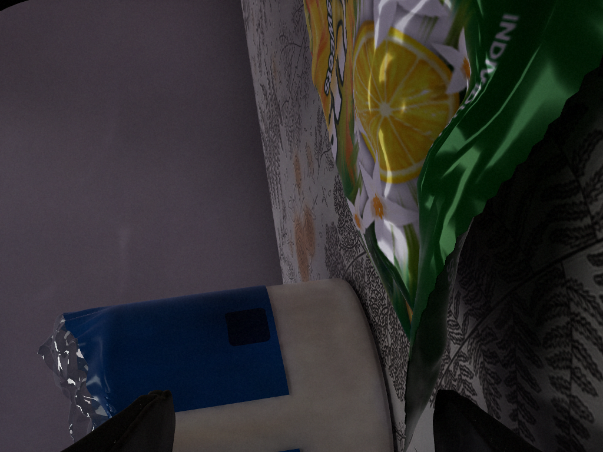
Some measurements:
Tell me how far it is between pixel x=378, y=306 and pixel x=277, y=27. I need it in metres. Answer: The direct distance between pixel x=378, y=306 and pixel x=277, y=27 works out to 0.219 m.
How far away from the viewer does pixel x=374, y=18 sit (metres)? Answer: By my estimate, pixel x=374, y=18 is 0.125 m from the camera.
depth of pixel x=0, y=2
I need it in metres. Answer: From the lens, pixel x=0, y=2 is about 0.258 m away.
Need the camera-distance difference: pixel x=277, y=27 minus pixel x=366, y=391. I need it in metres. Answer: The depth of pixel x=277, y=27 exceeds that of pixel x=366, y=391 by 0.155 m.
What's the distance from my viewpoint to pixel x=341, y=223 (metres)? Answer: The depth of pixel x=341, y=223 is 0.312 m.
